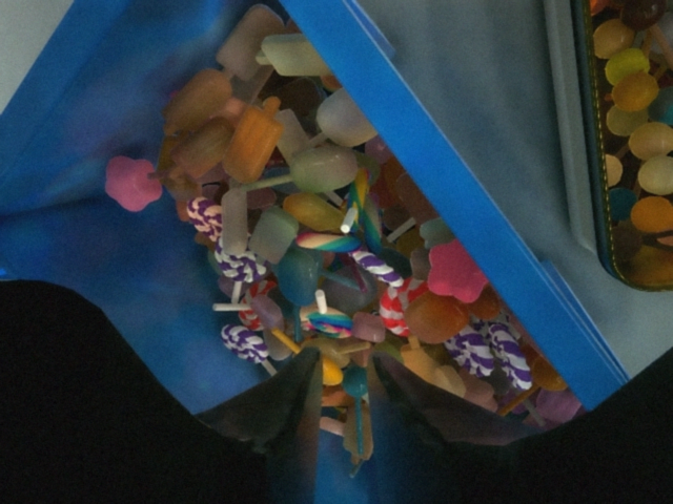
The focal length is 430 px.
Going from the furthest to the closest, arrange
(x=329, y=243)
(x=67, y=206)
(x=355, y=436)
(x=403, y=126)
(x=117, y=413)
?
(x=355, y=436), (x=67, y=206), (x=329, y=243), (x=403, y=126), (x=117, y=413)

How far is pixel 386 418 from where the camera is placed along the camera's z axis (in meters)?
0.086

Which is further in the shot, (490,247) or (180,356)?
(180,356)

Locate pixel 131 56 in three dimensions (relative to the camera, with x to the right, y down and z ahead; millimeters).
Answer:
(-61, -59, 128)

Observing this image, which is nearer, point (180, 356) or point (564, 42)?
point (564, 42)

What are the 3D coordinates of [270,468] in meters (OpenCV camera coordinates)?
(-0.006, 0.021, 0.041)

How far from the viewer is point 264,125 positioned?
0.146 metres

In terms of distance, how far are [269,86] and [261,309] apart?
102mm

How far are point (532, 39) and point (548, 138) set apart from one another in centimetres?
4.2

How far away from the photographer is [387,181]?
0.644 ft

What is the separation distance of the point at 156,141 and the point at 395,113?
131 millimetres

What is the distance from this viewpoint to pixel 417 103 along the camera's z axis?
0.096 metres

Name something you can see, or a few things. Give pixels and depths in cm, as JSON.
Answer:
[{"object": "striped swirl lollipop", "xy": [252, 349], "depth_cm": 19.6}, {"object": "rainbow swirl lollipop", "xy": [338, 328], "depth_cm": 17.5}, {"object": "ice lolly", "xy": [232, 201], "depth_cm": 16.9}]

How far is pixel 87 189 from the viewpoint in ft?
0.609

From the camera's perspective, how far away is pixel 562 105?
0.177m

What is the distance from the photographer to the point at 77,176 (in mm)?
170

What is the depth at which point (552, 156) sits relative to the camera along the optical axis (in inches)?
7.53

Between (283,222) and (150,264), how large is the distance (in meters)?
0.083
